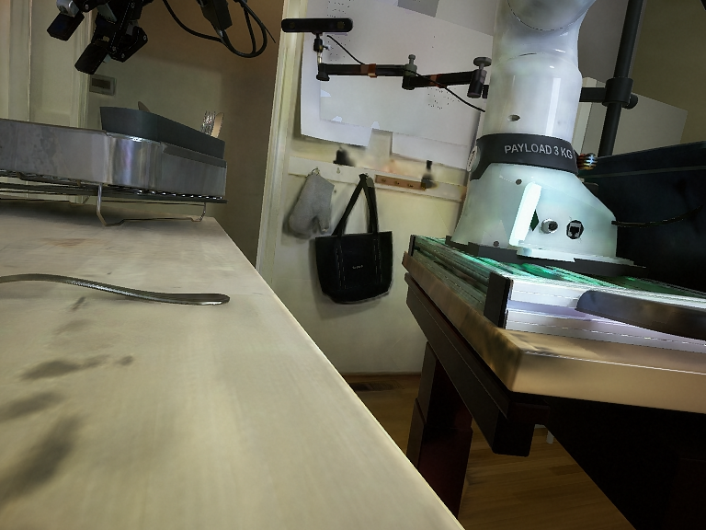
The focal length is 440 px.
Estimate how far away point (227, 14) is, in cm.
58.8
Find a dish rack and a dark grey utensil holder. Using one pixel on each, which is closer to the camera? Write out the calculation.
Dish rack: at (38, 155), depth ≈ 56.2 cm
Dark grey utensil holder: at (189, 143), depth ≈ 68.4 cm
Comparison: 56.2 < 68.4
Closer: dish rack
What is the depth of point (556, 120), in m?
0.514
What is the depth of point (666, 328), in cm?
27.2
